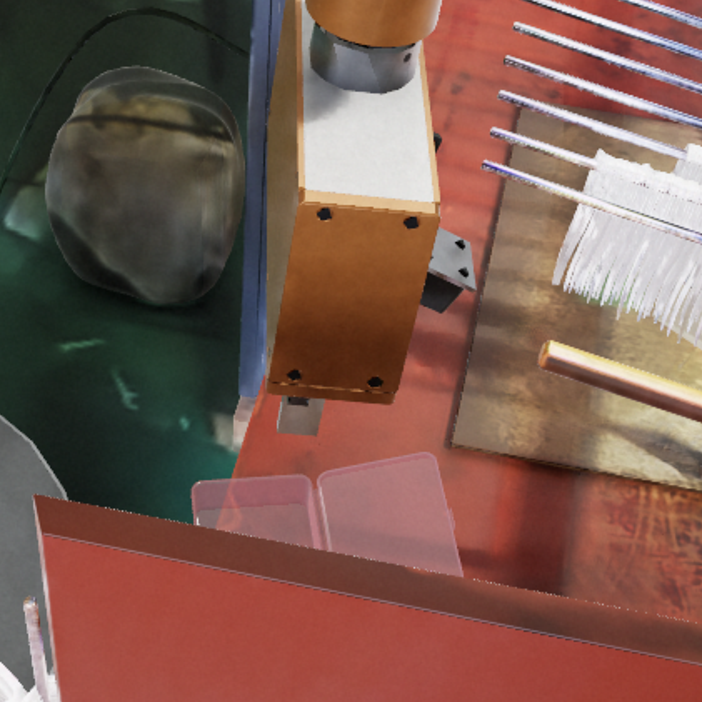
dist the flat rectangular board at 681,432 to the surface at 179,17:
110.2 cm
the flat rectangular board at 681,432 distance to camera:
88.1 cm
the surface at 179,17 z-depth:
184.1 cm
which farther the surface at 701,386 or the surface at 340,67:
the surface at 701,386
